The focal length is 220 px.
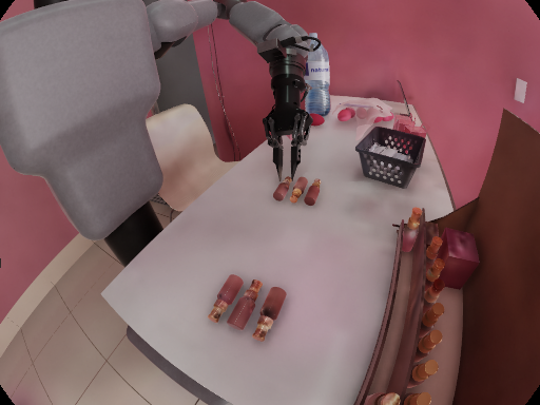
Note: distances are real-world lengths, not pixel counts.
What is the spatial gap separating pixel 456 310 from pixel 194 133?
1321mm

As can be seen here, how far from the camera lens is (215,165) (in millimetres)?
1310

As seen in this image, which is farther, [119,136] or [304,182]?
[304,182]

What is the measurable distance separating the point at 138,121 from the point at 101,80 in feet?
0.329

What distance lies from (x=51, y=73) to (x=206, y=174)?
3.695 ft

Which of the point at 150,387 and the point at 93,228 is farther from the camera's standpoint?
the point at 150,387

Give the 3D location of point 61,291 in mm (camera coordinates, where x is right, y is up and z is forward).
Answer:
(-1580, -676, 1082)

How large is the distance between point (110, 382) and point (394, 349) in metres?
1.271

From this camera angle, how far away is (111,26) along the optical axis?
19.0 centimetres

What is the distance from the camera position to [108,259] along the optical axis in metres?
1.336

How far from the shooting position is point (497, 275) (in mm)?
116

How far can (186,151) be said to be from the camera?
117.6cm

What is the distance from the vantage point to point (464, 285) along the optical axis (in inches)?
7.00

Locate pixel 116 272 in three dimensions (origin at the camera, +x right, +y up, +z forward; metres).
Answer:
(-1.051, -0.480, 1.237)

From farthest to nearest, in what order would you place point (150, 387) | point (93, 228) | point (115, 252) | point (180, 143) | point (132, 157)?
point (180, 143), point (150, 387), point (115, 252), point (132, 157), point (93, 228)

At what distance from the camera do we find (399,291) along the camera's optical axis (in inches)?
7.97

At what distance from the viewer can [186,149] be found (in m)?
1.175
